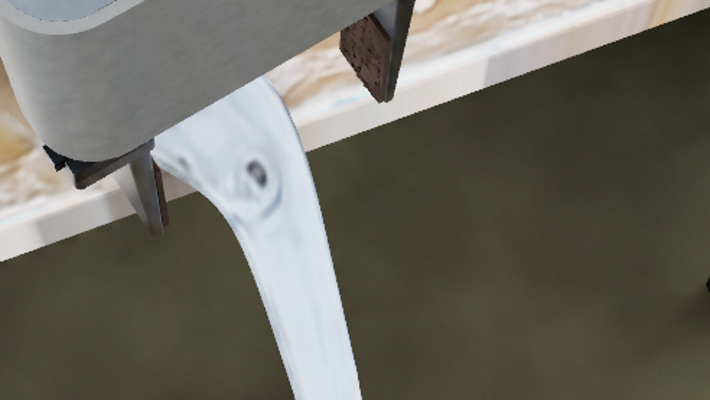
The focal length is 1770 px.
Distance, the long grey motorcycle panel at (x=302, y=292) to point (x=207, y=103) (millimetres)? 175
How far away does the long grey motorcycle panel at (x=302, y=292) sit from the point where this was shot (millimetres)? 670
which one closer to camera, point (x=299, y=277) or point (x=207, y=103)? point (x=207, y=103)
